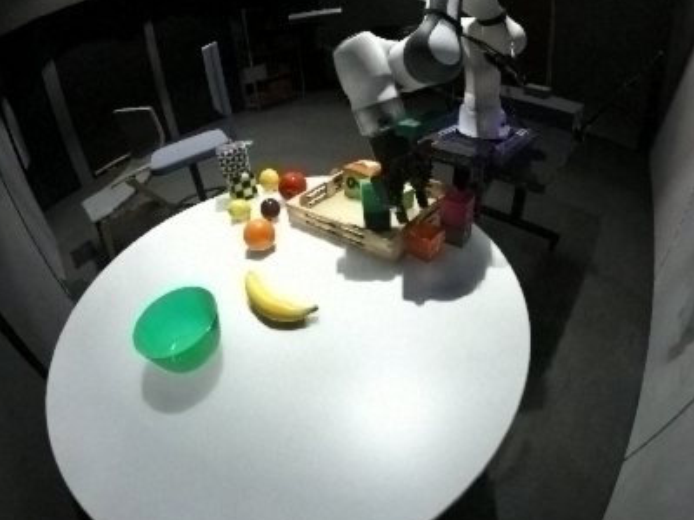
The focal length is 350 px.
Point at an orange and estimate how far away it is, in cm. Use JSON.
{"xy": [260, 233], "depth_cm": 69.8}
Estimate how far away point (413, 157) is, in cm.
62.0
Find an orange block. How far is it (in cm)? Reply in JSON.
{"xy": [430, 239], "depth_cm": 63.9}
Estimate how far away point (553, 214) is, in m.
2.143
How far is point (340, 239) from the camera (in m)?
0.733
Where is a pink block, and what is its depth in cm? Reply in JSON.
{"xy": [451, 207], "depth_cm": 64.8}
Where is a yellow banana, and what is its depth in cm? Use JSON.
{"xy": [253, 284], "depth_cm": 60.6}
